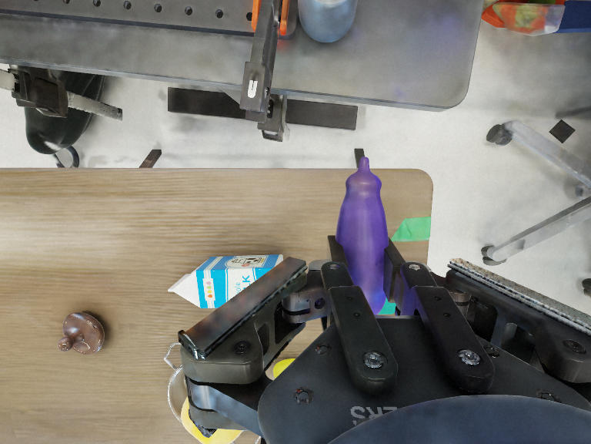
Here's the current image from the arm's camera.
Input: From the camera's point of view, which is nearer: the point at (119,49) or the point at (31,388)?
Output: the point at (119,49)
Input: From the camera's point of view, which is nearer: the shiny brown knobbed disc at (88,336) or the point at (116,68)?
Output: the point at (116,68)
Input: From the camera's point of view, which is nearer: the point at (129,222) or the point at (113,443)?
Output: the point at (129,222)
